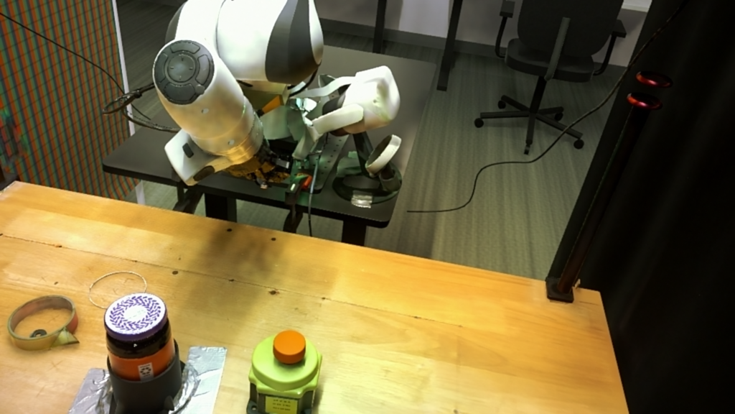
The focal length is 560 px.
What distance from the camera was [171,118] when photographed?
4.344 feet

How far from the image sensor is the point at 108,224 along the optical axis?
0.96 meters

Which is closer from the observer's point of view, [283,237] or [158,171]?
[283,237]

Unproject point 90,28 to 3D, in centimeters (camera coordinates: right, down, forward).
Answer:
(-88.8, -57.2, 180.9)

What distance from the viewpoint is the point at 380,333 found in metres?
0.82

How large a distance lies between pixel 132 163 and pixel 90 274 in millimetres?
351

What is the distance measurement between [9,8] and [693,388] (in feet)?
5.58

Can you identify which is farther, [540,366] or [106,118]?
[106,118]

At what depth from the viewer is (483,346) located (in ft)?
2.70

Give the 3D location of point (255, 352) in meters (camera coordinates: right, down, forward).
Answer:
(-0.137, 0.177, 0.687)

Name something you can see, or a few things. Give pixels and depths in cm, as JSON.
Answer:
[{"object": "white curved band", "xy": [394, 141], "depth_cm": 106.6}, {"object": "white vr headset", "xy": [376, 92], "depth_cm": 103.0}, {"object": "tape roll", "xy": [55, 300], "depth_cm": 79.0}, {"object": "emergency stop button", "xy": [291, 384], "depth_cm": 66.2}]

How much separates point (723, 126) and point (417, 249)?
1689 mm

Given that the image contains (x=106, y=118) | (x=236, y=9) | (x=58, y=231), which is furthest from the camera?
(x=106, y=118)

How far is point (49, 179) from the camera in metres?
1.76

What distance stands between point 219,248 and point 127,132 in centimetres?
143.4

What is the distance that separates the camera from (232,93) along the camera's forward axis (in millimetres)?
644

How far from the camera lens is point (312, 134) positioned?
106.8cm

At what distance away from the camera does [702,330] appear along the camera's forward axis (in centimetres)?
70.0
